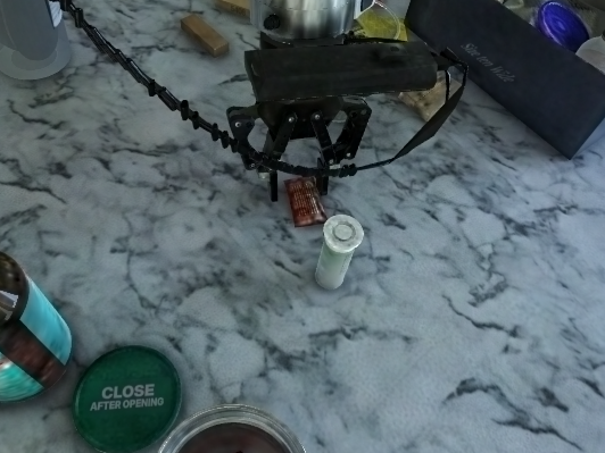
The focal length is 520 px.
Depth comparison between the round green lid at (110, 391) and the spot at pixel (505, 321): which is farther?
The more distant is the spot at pixel (505, 321).
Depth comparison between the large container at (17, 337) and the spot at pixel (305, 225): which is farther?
The more distant is the spot at pixel (305, 225).
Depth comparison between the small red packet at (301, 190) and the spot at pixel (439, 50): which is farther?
The more distant is the spot at pixel (439, 50).
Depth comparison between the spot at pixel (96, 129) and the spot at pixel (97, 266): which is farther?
The more distant is the spot at pixel (96, 129).
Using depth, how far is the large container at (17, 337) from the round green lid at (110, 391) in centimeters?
Close to 10.7 cm.
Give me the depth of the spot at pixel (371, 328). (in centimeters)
The camera is 49.0 cm from the spot at pixel (371, 328).
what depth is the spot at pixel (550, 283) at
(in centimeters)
53.6 cm.
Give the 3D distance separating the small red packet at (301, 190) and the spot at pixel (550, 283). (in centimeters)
Roughly 27.6 cm.
